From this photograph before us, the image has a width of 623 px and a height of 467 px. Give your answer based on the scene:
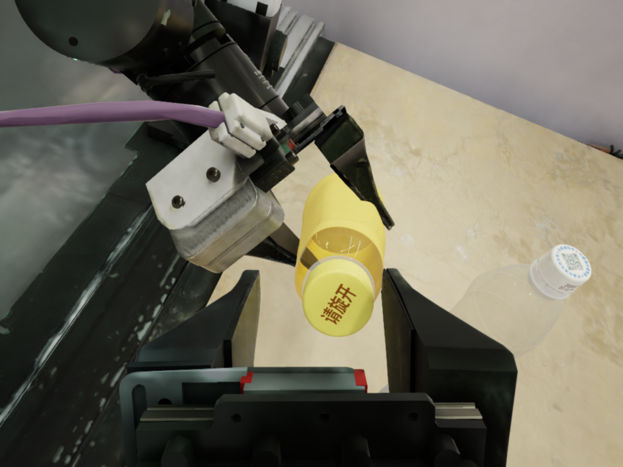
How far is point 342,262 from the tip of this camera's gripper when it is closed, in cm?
2.0

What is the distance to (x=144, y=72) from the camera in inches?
8.87

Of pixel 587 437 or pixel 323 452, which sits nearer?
pixel 323 452

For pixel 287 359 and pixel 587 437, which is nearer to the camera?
pixel 287 359

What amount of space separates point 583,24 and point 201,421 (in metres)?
0.805

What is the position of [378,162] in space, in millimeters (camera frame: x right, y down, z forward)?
(88, -93, 668)

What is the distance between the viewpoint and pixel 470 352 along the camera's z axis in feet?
0.438

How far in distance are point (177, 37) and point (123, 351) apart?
0.995 ft

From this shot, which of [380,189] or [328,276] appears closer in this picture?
[328,276]

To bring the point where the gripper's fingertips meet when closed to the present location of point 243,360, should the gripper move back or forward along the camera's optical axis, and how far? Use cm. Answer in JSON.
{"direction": "back", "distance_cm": 4.6}

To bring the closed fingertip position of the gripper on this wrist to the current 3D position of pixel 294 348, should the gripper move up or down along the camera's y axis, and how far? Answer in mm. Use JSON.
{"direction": "down", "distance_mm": 81}

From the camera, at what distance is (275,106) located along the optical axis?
10.95 inches

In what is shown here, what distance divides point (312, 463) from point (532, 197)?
2.209 ft

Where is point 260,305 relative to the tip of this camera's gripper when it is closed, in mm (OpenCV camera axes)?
(-54, 43, 292)

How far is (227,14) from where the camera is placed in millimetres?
493

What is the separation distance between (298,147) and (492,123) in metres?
0.624

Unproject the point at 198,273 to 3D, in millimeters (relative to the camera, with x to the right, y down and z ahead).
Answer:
(-117, 41, 522)

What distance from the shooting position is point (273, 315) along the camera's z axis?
1.637 feet

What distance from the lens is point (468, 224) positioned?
0.643 metres

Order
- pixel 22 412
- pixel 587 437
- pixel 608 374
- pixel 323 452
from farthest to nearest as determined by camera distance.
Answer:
pixel 608 374 > pixel 587 437 > pixel 22 412 > pixel 323 452

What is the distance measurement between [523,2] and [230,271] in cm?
57.0

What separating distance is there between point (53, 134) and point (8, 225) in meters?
0.126

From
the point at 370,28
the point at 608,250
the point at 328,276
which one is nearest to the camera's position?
the point at 328,276

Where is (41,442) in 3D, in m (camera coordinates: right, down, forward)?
(-0.205, 0.159, 0.386)

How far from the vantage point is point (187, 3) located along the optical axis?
0.233 meters

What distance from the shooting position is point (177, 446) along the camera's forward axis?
111 millimetres

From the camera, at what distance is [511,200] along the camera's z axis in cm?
69.1
